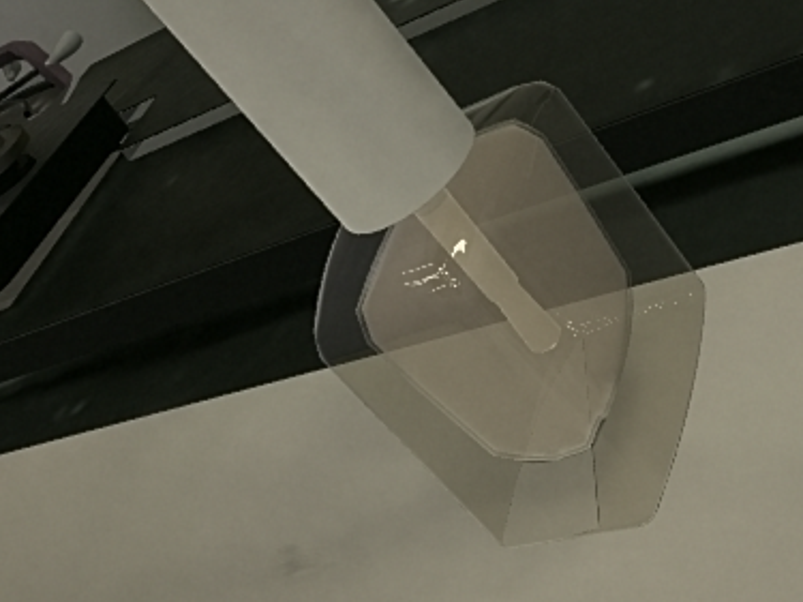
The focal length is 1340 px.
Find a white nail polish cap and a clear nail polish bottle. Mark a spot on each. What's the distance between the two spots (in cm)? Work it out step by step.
White nail polish cap: at (388, 153), depth ≈ 11.7 cm
Clear nail polish bottle: at (585, 380), depth ≈ 12.2 cm
Offset across the image ≈ 2.7 cm
Depth offset = 12.2 - 11.7 = 0.5 cm
Straight-line distance = √(offset across the image² + depth offset²) = √(2.7² + 0.5²) = 2.7 cm
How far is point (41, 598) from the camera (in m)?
0.18
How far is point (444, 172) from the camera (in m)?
0.12
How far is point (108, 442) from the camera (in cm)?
20.4
